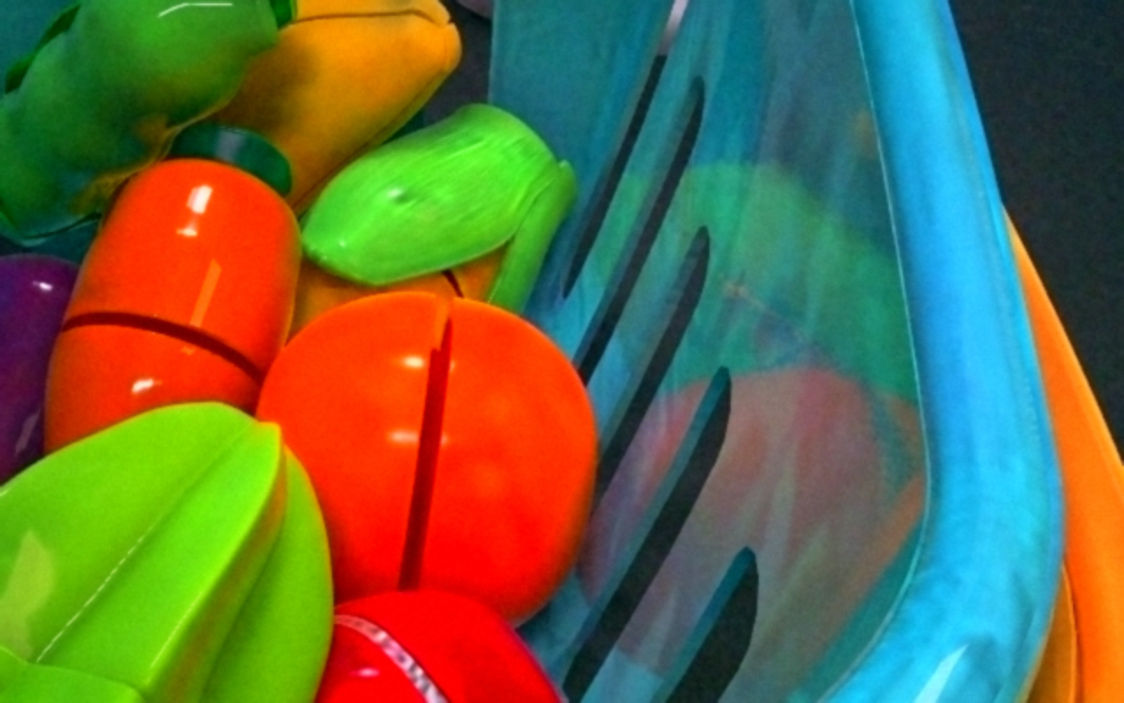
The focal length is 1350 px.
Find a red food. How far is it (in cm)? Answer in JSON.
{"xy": [439, 637], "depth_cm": 17.2}
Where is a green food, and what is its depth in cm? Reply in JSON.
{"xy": [420, 185], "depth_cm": 24.6}
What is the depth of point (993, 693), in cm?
8.7
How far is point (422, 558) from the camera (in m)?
0.196
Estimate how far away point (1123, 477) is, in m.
0.108
